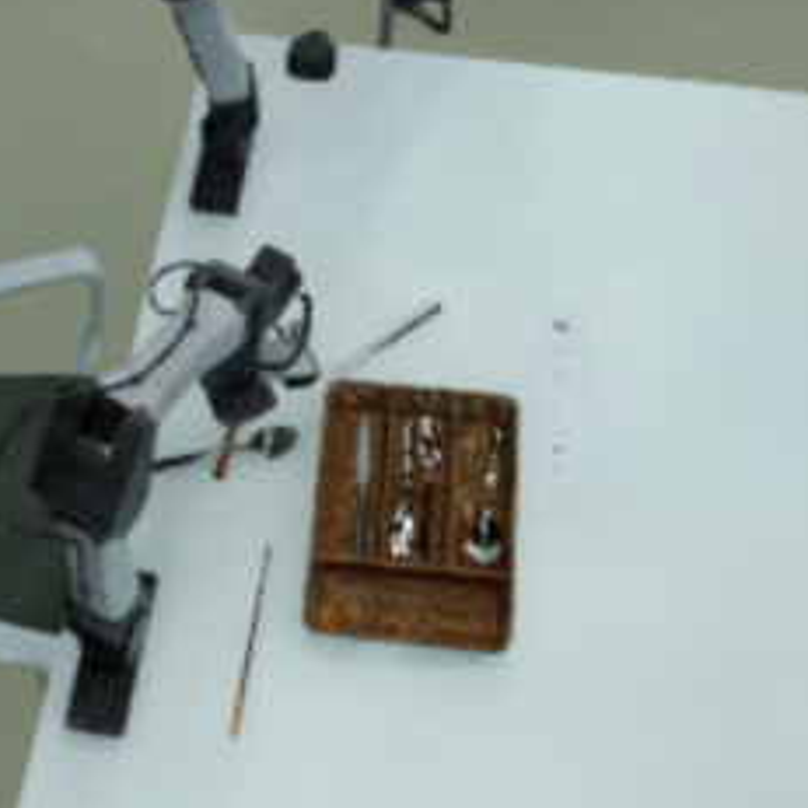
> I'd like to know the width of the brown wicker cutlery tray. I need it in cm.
Something like 25 centimetres.
